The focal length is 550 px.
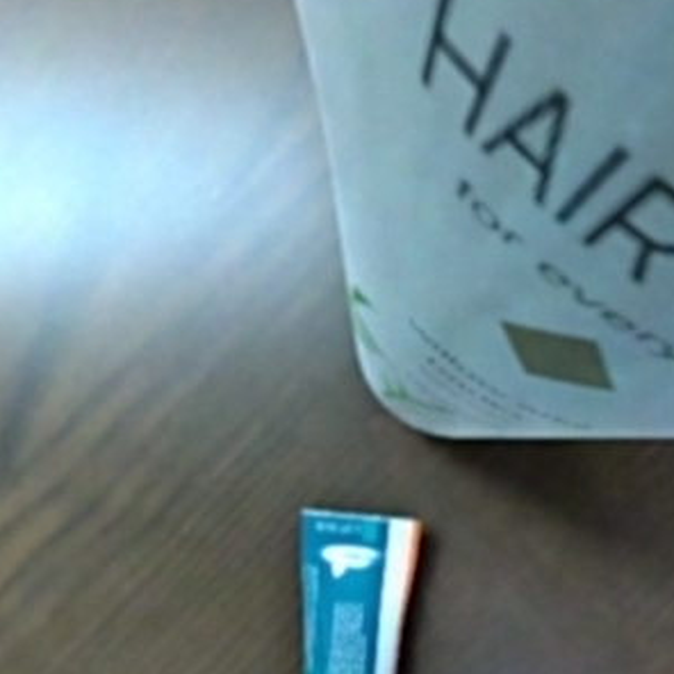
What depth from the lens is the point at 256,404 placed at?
161 millimetres

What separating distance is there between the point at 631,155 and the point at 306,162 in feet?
0.51

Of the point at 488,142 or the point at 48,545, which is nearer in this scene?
the point at 488,142

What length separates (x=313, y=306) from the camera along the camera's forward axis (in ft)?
0.54

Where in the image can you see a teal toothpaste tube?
(344, 586)

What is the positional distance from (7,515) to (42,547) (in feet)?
0.04

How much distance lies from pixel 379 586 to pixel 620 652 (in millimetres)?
80

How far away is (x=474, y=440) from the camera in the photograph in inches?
6.15

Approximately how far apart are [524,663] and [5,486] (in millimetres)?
166

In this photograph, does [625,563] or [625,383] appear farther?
[625,563]

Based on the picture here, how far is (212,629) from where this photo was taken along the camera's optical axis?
150 mm

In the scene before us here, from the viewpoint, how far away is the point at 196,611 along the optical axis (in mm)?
151

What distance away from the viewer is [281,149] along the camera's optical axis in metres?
0.17

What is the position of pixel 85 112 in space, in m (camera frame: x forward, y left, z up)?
(0.177, 0.069, 0.056)

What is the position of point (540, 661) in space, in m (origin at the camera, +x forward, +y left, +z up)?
(0.144, -0.063, -0.100)

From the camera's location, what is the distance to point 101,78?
178 mm

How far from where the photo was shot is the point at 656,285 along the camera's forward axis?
0.089ft

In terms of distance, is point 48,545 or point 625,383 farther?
point 48,545
